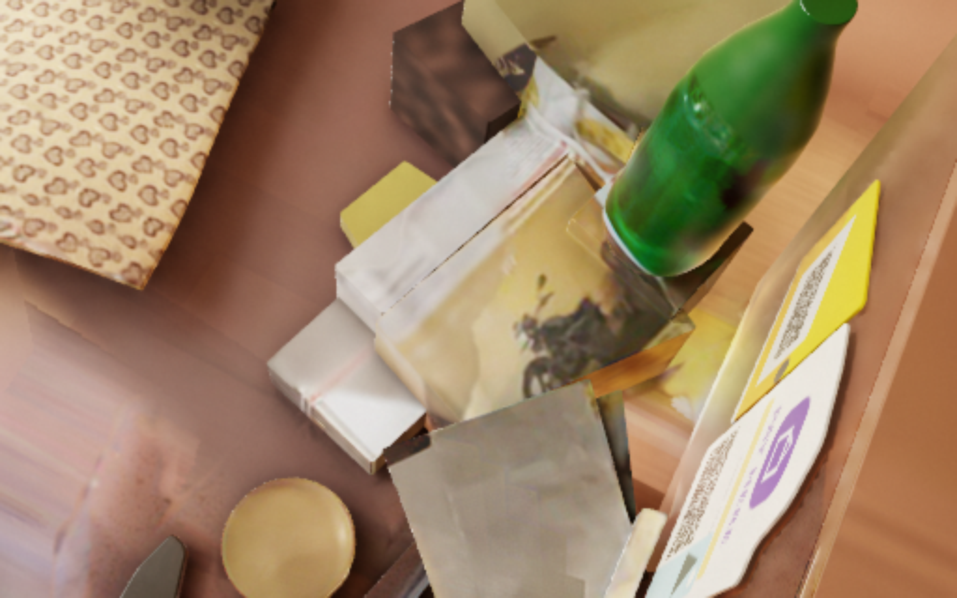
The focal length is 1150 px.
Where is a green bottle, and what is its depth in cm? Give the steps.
Position in the image: (744, 152)
Opposite edges: (680, 78), (786, 171)
Apparent size = sqrt((786 - 680)^2 + (171 - 78)^2) = 141 px
Actual size ≈ 7.2 cm
Depth = focal length * actual size / apparent size = 1150 * 7.2 / 141 = 58.7 cm
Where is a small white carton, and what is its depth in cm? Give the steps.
Position in the image: (382, 417)
Opposite edges: (316, 423), (381, 357)
Apparent size = sqrt((381 - 316)^2 + (423 - 357)^2) = 93 px
Actual size ≈ 5.9 cm
Depth = focal length * actual size / apparent size = 1150 * 5.9 / 93 = 73.0 cm
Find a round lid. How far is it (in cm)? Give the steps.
Position in the image: (301, 533)
Opposite edges: (222, 538), (354, 538)
Apparent size = 354 - 222 = 132 px
Actual size ≈ 8.0 cm
Depth = focal length * actual size / apparent size = 1150 * 8.0 / 132 = 69.7 cm
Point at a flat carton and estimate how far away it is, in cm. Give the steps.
Position in the image: (357, 284)
Opposite edges: (347, 305), (539, 132)
Apparent size = sqrt((539 - 347)^2 + (305 - 132)^2) = 258 px
Actual size ≈ 17.1 cm
Depth = focal length * actual size / apparent size = 1150 * 17.1 / 258 = 76.2 cm
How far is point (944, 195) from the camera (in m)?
0.416
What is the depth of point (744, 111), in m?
0.553
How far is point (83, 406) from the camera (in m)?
0.754
